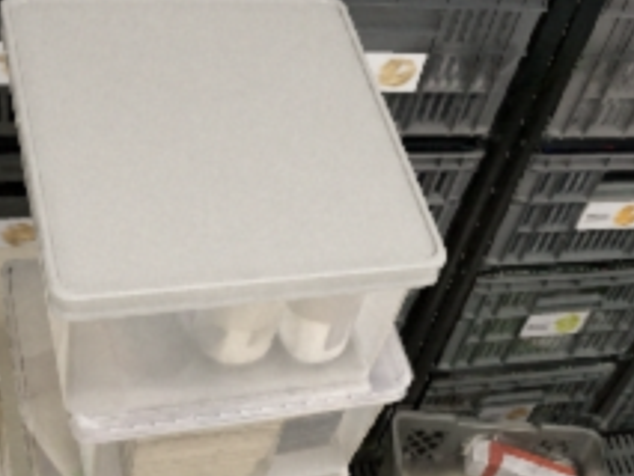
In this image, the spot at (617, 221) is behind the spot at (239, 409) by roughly 32 in.
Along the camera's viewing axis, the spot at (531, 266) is 74 in out.
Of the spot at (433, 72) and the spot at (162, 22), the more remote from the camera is the spot at (433, 72).
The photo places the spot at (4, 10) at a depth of 39 in.
